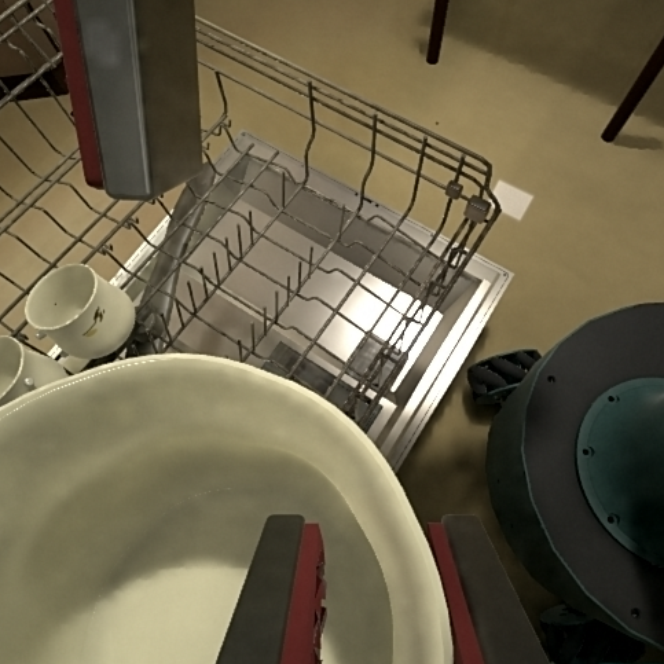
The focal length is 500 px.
I want to know how far the white cup at column 98, row 318 is from the camera. In centimetres, please. Leave out the unit.
43.1
Q: distance between the spot at column 201, row 469 and the white cup at column 98, row 318 in centimetres? Leave out the unit.
36.5
What's the range from the camera to the spot at column 556, row 573 in centimetres? Leave out the unit.
67.4
Give me the direct distance from the spot at column 18, row 308 to the spot at column 191, row 88. In centimetres, please. Leave out the unit.
119.9
How do the spot at column 375, row 439 and the spot at column 191, row 88 compare, which is closer to the camera?
spot at column 191, row 88
Verify: the spot at column 201, row 469 has smaller depth from the camera than the spot at column 18, row 308. Yes or no?
Yes.
